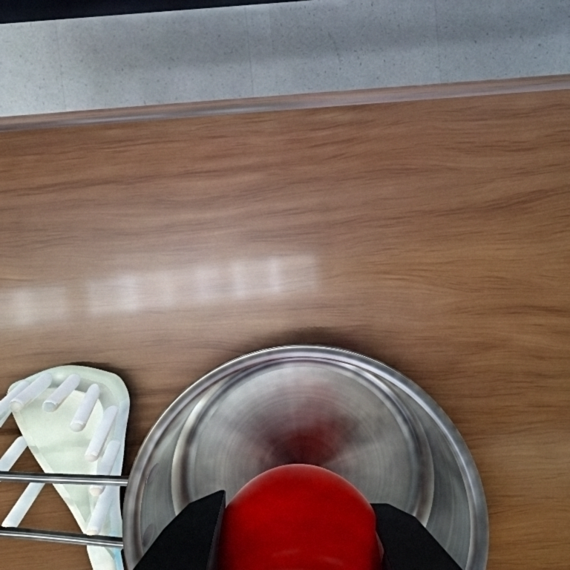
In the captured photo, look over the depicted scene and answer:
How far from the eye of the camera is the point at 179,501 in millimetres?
112

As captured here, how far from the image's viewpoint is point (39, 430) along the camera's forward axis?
105mm

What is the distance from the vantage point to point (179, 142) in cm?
11.2

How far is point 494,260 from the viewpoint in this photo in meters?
0.114

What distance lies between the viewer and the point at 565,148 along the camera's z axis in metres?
0.113

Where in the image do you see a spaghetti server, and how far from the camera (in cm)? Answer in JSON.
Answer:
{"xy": [82, 418], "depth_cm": 9.2}

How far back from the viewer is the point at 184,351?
0.114 metres

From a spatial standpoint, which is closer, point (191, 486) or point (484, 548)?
point (484, 548)

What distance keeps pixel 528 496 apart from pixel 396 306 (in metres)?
0.081

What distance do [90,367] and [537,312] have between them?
6.05 inches

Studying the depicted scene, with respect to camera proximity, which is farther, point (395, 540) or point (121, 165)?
point (121, 165)

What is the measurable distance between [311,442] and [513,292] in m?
0.086

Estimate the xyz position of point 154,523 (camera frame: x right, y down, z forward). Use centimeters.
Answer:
(-3.8, 7.0, 9.8)

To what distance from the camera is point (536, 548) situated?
0.118 metres

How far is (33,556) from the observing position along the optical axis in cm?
11.6

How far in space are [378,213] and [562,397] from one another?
0.090 meters

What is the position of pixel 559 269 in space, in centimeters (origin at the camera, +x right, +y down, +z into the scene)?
(9.4, -0.5, 11.4)
